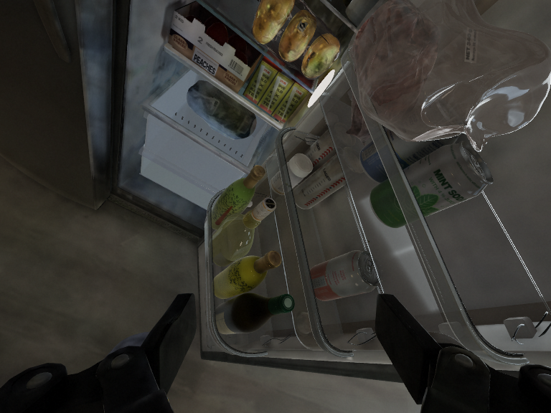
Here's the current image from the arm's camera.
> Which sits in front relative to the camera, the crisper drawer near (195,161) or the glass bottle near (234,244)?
the glass bottle
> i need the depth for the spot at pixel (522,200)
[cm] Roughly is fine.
about 27 cm
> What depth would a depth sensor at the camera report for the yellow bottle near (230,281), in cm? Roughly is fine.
about 50 cm
